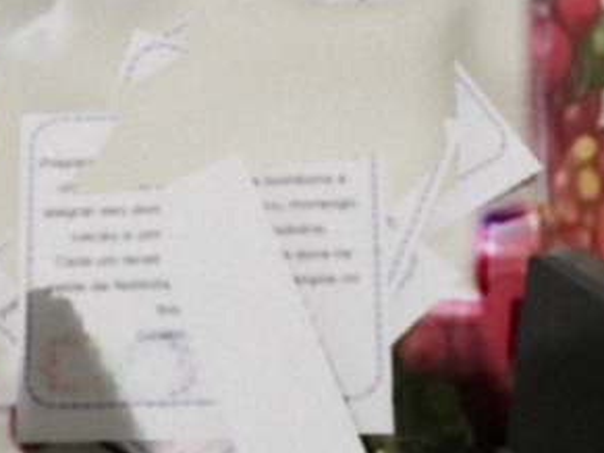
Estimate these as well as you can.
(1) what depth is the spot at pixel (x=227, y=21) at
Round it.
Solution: 12 centimetres
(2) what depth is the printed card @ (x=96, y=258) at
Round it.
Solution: 11 centimetres
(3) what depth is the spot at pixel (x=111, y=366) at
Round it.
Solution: 11 centimetres
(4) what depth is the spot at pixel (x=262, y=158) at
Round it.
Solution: 12 centimetres
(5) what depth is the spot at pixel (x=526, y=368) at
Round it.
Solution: 9 centimetres
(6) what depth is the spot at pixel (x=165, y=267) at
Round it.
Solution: 11 centimetres
